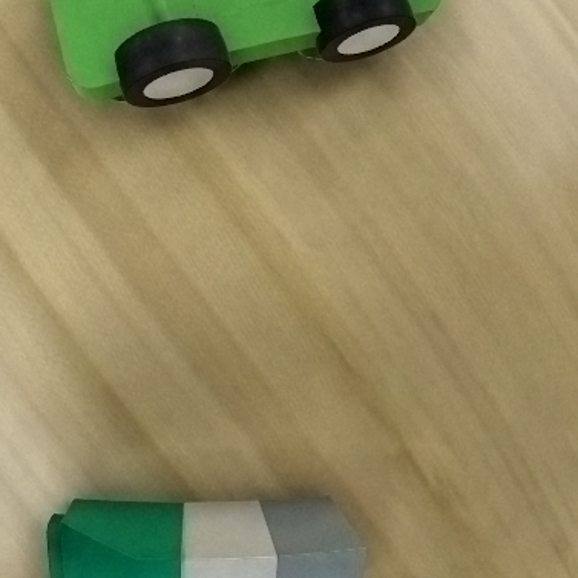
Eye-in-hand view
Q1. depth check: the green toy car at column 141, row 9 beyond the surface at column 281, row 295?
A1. no

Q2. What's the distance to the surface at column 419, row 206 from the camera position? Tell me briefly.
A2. 14.4 centimeters.

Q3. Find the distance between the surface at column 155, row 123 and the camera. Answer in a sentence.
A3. The camera is 13.1 centimeters from the surface at column 155, row 123.

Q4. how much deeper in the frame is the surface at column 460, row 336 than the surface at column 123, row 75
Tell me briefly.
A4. 4.1 centimeters behind.

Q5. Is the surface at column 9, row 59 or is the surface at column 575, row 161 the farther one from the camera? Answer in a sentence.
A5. That would be the surface at column 575, row 161.

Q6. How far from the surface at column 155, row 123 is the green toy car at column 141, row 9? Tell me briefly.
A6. Looks like 3.1 centimeters.

